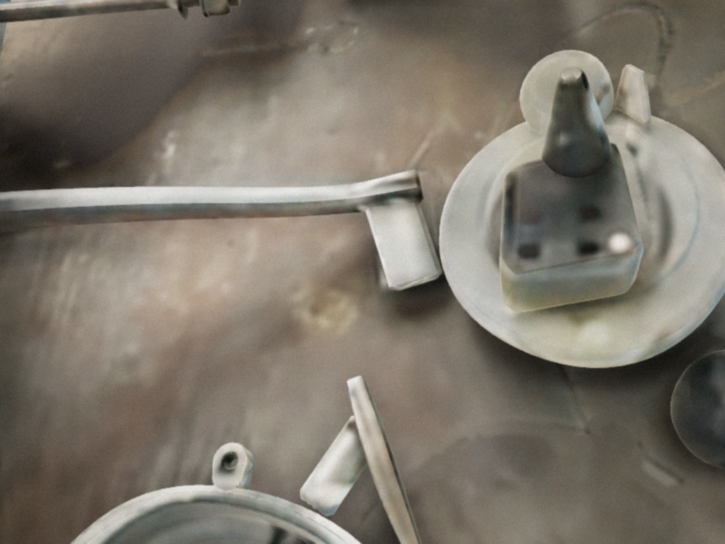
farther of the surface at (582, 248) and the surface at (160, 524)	the surface at (160, 524)
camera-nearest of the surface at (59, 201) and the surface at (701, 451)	the surface at (701, 451)
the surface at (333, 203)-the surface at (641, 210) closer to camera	the surface at (641, 210)
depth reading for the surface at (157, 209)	29.5 centimeters
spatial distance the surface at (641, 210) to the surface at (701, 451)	8.3 centimeters
